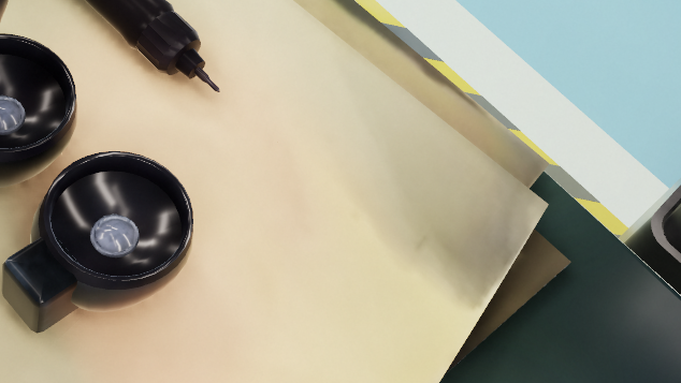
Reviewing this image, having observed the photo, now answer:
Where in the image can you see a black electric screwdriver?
(145, 23)

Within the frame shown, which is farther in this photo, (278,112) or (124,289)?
(278,112)

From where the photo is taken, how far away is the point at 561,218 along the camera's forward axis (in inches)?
29.24

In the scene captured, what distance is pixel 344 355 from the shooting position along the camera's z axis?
0.629m

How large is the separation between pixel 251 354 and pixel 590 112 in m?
1.334

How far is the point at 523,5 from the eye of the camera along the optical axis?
1930 mm

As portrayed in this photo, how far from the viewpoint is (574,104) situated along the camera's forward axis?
1855 millimetres

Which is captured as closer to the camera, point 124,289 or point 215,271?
point 124,289

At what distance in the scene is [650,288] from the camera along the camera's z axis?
735 millimetres

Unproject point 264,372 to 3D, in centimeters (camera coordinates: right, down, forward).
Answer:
(-3.9, 9.4, 61.0)

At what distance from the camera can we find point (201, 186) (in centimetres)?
65.6

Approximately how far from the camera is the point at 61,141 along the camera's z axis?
59.9cm

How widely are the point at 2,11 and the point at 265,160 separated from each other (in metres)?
0.186

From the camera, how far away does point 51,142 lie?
0.591 m

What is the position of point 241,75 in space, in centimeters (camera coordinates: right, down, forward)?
(-6.0, -7.0, 70.1)

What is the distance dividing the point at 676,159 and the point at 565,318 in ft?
3.997

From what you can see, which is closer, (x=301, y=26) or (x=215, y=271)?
(x=215, y=271)

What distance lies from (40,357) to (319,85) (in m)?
0.242
